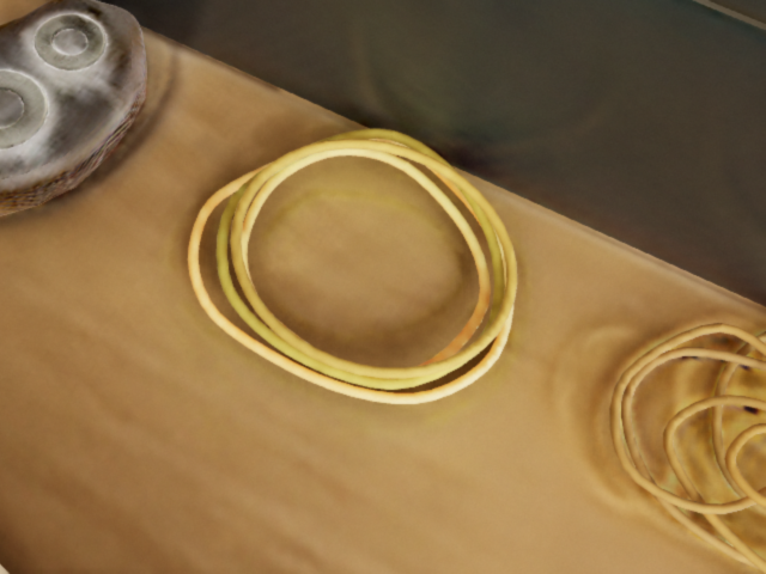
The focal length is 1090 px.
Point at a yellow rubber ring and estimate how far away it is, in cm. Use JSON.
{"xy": [397, 164], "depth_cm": 22.2}
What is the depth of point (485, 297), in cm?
20.9
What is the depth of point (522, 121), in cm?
20.6
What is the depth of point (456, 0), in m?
0.187
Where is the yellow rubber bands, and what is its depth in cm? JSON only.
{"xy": [235, 249], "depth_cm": 20.6}
